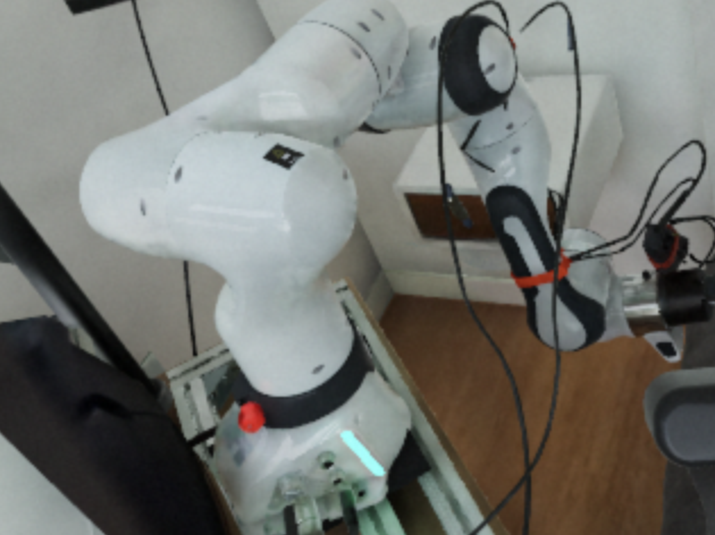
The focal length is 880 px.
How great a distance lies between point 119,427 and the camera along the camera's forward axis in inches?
34.03

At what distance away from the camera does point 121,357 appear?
42.27 inches

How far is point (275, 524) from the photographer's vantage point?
2.899 ft

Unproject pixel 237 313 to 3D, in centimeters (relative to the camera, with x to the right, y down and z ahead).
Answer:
(-9.9, 3.8, 74.7)

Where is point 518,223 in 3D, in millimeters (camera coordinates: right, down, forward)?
(195, -54, 1045)

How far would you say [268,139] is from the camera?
67.4 cm

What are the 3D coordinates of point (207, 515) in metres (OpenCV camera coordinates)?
(-0.125, 0.210, 0.767)

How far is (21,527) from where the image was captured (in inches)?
33.57

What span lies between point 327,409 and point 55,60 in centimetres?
82.9

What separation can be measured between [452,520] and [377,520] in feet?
0.27

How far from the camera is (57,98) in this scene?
138.4 cm

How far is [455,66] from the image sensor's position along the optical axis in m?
0.87

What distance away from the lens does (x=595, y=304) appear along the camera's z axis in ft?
3.60

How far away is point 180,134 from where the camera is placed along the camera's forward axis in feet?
2.36

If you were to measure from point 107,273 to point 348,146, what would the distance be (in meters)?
0.66
